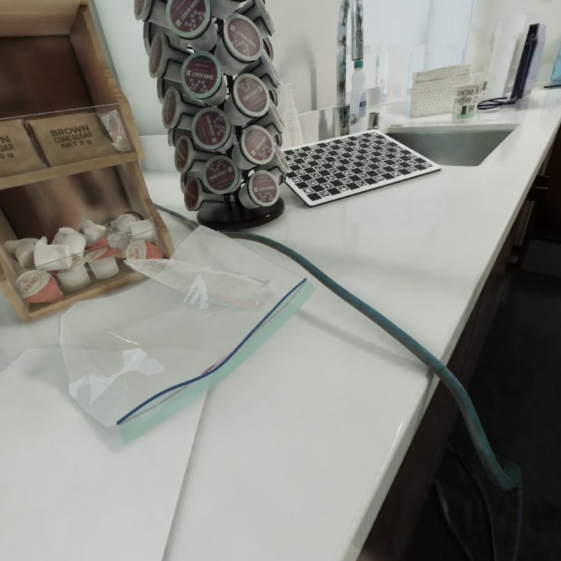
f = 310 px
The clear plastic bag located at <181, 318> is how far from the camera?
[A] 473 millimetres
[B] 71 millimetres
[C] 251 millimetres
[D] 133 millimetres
C
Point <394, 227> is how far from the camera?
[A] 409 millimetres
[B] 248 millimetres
A
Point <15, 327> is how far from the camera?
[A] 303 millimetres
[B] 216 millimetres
A
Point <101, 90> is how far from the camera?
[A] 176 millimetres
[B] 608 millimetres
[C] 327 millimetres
C
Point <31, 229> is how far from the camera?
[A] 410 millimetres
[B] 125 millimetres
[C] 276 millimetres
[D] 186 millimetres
A
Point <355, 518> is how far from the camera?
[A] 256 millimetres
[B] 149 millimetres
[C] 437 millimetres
B
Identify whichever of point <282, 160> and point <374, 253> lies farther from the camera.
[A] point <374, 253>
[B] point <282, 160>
B
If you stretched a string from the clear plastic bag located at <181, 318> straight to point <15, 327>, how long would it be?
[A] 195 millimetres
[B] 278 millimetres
A
